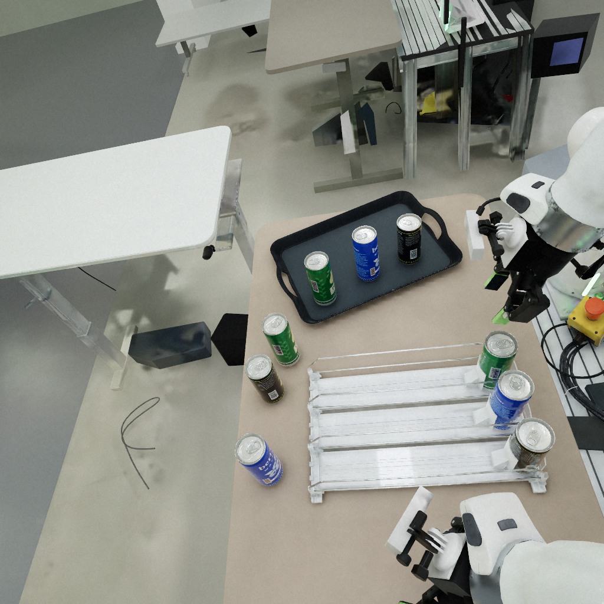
- the white can dispenser rack at pixel (360,457) distance from the green soda can at pixel (495,357) (feet): 1
- the black drink can at pixel (532,433) distance from point (160,483) (feet): 5
- point (148,488) distance from point (108,373) (feet): 2
- the blue water can at pixel (509,387) distance from point (171,430) (feet): 5
- point (51,565) distance from point (288,406) (feet): 5
